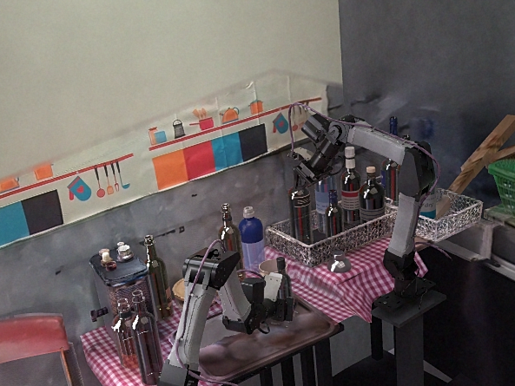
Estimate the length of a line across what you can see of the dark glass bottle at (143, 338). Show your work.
Real size ≈ 6.5 cm
Endpoints: (133, 341), (158, 336)
Size in the image = √((158 - 133)² + (341 - 336)²) = 25 px
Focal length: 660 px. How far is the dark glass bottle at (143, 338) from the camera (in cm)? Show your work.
Distance from the camera = focal length · real size / size in the image = 660 · 6.5 / 25 = 171.6 cm
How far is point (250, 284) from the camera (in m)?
1.76
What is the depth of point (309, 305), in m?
1.98
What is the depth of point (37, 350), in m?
1.79
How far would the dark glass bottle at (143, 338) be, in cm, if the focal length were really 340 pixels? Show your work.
Distance from the camera = focal length · real size / size in the image = 340 · 6.5 / 25 = 88.4 cm
